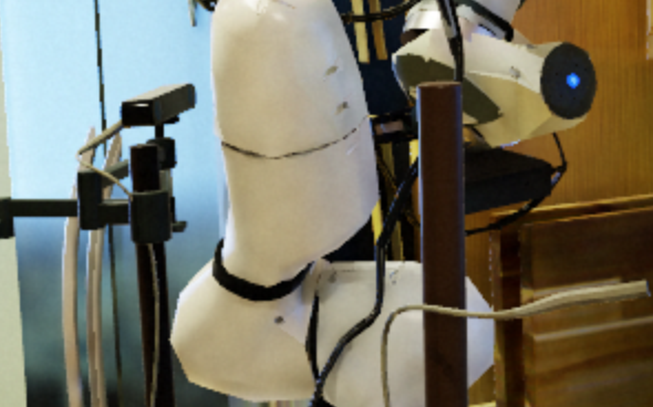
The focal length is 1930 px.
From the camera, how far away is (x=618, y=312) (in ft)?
6.768

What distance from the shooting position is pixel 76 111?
2.539 metres

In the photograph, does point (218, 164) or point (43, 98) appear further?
point (43, 98)

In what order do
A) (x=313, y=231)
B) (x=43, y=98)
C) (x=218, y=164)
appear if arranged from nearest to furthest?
(x=313, y=231) → (x=218, y=164) → (x=43, y=98)

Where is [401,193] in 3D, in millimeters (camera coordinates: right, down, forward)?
(58, -8, 1481)

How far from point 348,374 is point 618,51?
34.30 inches

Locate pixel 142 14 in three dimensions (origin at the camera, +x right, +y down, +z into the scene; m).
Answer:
(-0.218, -0.224, 2.294)

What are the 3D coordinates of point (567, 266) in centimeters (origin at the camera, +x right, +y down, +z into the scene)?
(25.3, 6.6, 202.8)

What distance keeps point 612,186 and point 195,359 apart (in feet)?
2.811

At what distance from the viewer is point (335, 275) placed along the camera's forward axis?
1486 millimetres

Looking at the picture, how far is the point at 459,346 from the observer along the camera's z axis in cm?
119.7

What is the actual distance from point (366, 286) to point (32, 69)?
4.355 feet

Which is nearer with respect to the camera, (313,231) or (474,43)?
(313,231)

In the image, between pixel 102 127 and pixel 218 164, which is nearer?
pixel 218 164

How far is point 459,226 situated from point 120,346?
1.343 metres

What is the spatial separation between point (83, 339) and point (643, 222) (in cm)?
87.9

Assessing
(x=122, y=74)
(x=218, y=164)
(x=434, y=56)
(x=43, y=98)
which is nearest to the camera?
(x=434, y=56)

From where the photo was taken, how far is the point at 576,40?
2185 millimetres

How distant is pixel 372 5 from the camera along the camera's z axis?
207.4cm

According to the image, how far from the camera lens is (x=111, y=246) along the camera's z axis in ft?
8.115

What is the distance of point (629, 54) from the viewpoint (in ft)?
7.282

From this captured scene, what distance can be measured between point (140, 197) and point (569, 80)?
0.400 metres

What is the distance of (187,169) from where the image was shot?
2224 millimetres
